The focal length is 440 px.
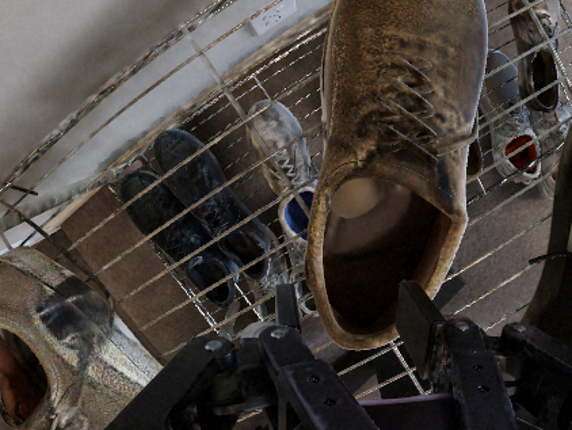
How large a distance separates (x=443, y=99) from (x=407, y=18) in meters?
0.048

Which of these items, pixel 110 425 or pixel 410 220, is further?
pixel 410 220

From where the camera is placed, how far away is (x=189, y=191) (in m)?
0.684

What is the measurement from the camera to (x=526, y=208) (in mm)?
880

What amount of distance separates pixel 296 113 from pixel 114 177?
375 mm

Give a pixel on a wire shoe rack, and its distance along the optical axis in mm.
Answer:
[44,205], 524 mm

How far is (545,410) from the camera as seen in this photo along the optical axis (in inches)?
4.04

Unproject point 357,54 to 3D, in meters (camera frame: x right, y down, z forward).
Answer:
(0.038, -0.086, 0.222)

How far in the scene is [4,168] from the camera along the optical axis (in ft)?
1.320

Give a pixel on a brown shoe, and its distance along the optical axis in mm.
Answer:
(384, 18), 213 mm

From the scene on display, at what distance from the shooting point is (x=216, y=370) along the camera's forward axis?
0.109 m

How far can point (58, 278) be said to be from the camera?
314mm

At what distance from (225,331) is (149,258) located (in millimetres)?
269

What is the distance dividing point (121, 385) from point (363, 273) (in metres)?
0.202

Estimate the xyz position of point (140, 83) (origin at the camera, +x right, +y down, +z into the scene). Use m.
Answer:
(-0.177, -0.162, 0.496)

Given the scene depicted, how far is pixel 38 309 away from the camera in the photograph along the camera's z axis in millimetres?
278

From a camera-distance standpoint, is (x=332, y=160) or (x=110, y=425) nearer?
(x=110, y=425)

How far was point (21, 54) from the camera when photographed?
9.62 inches

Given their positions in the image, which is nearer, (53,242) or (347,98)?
(347,98)
